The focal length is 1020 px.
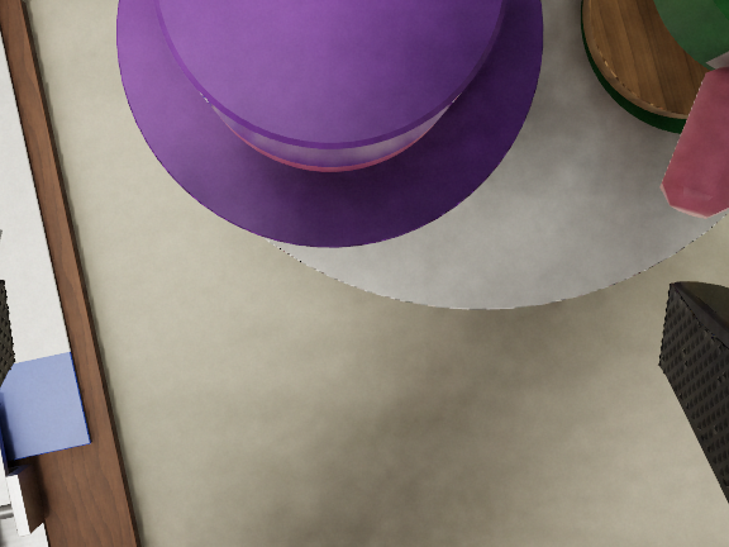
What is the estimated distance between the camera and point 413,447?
13.14 inches

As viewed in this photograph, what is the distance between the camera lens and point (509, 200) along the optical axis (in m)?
0.251

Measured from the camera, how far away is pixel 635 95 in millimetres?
245

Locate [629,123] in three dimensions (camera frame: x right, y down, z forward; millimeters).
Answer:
(65, -37, 252)

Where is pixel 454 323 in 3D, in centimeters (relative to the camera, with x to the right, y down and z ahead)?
(2.9, 1.6, 33.3)

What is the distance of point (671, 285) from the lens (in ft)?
0.350

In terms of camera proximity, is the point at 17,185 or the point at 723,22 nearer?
the point at 723,22

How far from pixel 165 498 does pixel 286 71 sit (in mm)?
225

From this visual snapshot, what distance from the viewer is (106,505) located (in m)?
0.324

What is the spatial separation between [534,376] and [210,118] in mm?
185

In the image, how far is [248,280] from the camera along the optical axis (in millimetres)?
331

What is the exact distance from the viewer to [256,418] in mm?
332

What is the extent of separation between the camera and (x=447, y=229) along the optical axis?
0.251m

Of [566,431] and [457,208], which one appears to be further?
[566,431]

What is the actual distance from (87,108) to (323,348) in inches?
4.29

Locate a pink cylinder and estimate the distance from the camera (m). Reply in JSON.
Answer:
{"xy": [705, 156], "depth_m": 0.188}

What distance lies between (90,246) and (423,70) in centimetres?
21.4
